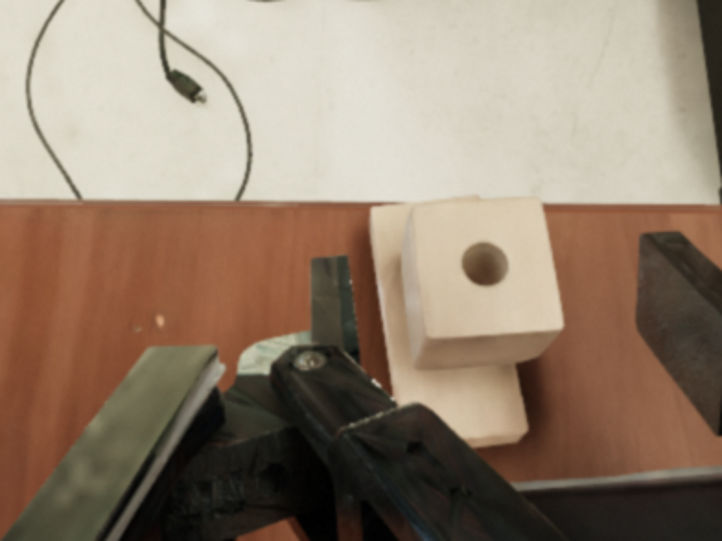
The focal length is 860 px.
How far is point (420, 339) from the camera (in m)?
0.180
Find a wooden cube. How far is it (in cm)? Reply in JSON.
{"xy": [470, 315], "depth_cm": 17.5}
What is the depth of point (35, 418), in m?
0.212
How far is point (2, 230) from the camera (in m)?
0.234
